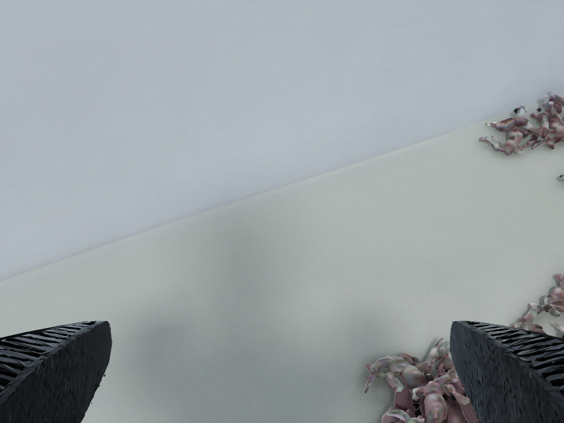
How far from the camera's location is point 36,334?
151mm

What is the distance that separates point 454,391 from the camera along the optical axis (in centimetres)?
36.0

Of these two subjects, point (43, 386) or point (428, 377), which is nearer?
point (43, 386)

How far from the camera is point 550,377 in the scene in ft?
0.402

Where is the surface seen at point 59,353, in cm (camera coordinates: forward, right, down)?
(13.8, -4.9, 3.1)

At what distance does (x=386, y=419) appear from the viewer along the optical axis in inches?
15.01

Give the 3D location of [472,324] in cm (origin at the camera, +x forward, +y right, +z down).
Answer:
(16.7, 5.1, 3.0)

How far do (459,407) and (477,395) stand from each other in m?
0.245

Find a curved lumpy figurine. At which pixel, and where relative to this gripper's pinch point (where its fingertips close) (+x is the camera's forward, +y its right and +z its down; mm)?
[399, 414], offset (153, 65, 81)

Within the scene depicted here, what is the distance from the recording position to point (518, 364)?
13.0 centimetres

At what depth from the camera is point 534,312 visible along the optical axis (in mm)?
436

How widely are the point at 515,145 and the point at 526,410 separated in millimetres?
464

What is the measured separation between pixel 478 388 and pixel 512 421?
2.0cm

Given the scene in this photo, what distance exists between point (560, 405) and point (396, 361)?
305 mm

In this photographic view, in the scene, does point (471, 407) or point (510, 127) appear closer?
point (471, 407)

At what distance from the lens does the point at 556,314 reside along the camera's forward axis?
1.435ft

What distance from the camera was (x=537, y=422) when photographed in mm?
121

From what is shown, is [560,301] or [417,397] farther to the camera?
[560,301]
